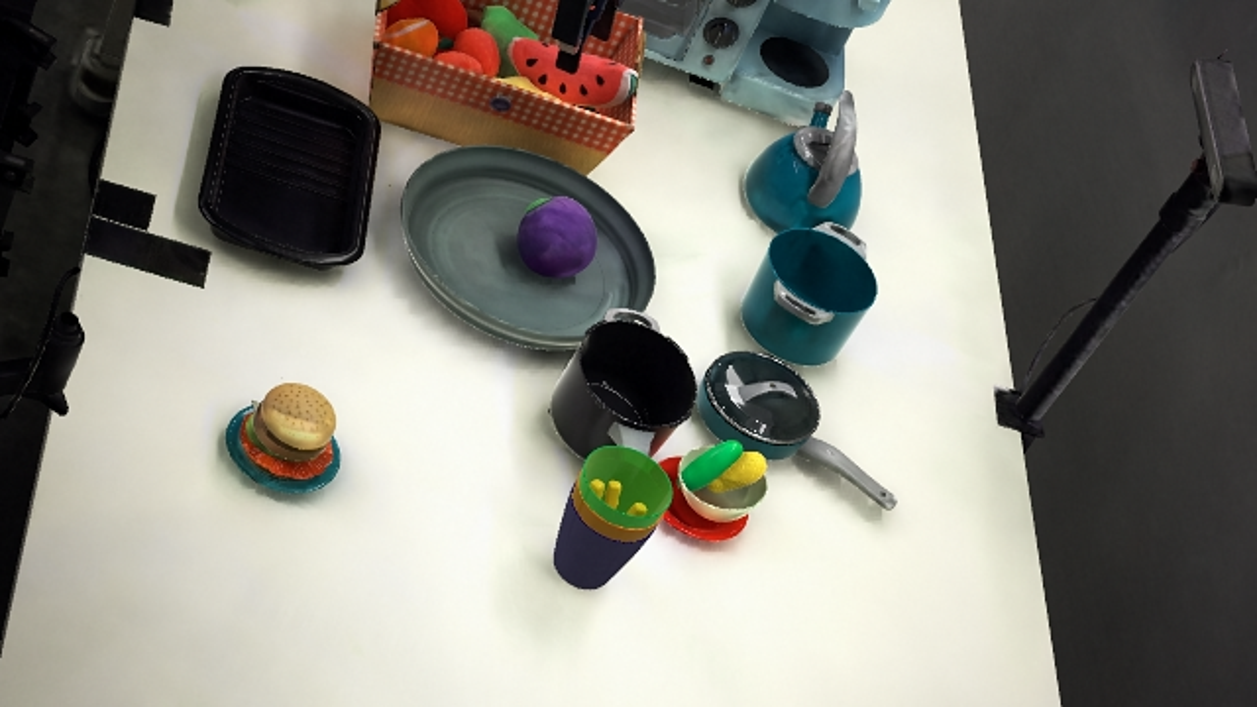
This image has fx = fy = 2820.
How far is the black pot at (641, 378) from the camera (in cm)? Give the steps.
Real size ≈ 13.5 cm
Opposite edges: (566, 445), (672, 339)
Size in the image = √((672 − 566)² + (445 − 339)²) = 150 px
Distance from the camera = focal length × real size / size in the image = 2820 × 13.5 / 150 = 253.8 cm
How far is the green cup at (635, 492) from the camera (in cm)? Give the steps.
Real size ≈ 7.9 cm
Opposite edges: (583, 466), (667, 508)
Size in the image = √((667 − 583)² + (508 − 466)²) = 94 px
Distance from the camera = focal length × real size / size in the image = 2820 × 7.9 / 94 = 237.0 cm
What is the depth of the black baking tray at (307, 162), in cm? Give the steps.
Real size ≈ 15.6 cm
Opposite edges: (208, 150), (373, 185)
Size in the image = √((373 − 208)² + (185 − 150)²) = 169 px
Distance from the camera = focal length × real size / size in the image = 2820 × 15.6 / 169 = 260.3 cm
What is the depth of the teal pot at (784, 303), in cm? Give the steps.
Real size ≈ 10.9 cm
Opposite edges: (762, 260), (857, 324)
Size in the image = √((857 − 762)² + (324 − 260)²) = 115 px
Distance from the camera = focal length × real size / size in the image = 2820 × 10.9 / 115 = 267.3 cm
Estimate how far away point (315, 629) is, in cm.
224.1
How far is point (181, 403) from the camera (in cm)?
235.8
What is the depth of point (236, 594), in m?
2.24
